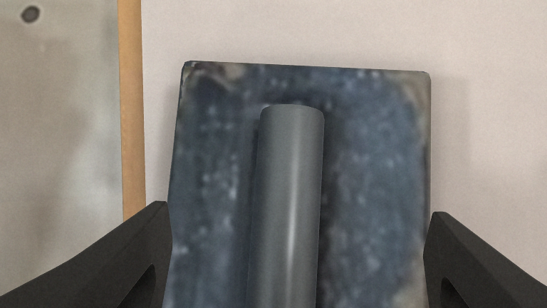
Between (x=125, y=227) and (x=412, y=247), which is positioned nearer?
(x=125, y=227)

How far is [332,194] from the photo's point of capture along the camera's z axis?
0.607 ft

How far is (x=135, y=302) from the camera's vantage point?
0.341ft

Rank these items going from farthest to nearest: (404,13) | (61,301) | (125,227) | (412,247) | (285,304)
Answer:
(404,13)
(412,247)
(285,304)
(125,227)
(61,301)

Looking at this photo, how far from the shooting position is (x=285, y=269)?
15.6 cm

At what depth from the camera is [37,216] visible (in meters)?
0.338

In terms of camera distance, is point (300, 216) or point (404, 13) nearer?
point (300, 216)

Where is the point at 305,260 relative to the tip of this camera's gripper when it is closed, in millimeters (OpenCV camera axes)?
(5, 17, 41)

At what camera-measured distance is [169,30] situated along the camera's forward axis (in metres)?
0.248

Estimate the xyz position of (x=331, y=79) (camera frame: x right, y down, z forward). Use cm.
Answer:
(2.3, -2.9, 19.4)

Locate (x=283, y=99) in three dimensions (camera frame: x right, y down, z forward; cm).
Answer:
(0.4, -2.1, 19.3)

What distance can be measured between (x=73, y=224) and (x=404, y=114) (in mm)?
244

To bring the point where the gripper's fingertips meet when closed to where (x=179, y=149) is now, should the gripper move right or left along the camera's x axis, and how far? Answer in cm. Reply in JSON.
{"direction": "left", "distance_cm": 4.2}

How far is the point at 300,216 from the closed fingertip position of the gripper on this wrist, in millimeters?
42

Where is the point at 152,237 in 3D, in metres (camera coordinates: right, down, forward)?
(-0.025, 0.017, 0.103)

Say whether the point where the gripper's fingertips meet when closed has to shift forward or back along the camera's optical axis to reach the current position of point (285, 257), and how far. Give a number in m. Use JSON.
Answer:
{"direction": "forward", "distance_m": 0.039}

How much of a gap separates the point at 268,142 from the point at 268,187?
15 millimetres

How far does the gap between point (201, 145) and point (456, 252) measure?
116 mm

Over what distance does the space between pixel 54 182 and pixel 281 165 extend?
9.34 inches

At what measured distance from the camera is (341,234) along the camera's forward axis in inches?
7.16

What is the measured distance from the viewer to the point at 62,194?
0.341 meters

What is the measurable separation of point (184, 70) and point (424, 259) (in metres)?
0.122

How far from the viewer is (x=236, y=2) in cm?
25.0

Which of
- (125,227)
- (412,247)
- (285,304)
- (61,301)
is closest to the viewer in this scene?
(61,301)

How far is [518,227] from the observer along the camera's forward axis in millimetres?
222

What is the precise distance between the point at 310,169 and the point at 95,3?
0.910 ft

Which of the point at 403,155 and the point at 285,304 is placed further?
the point at 403,155
